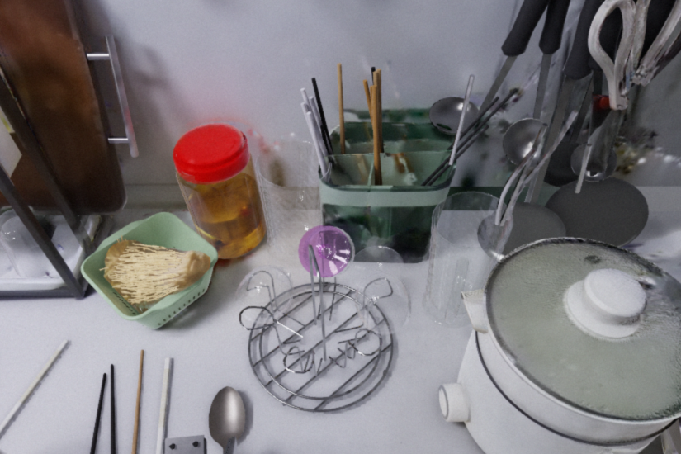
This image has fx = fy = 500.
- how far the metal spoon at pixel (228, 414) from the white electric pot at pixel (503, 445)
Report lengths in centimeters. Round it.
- 26 centimetres
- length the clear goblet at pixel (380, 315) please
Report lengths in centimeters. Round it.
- 10 centimetres
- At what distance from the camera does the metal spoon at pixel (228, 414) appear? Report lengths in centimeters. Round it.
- 51 centimetres
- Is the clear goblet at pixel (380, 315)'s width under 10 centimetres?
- yes
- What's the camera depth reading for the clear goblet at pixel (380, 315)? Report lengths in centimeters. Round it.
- 50 centimetres
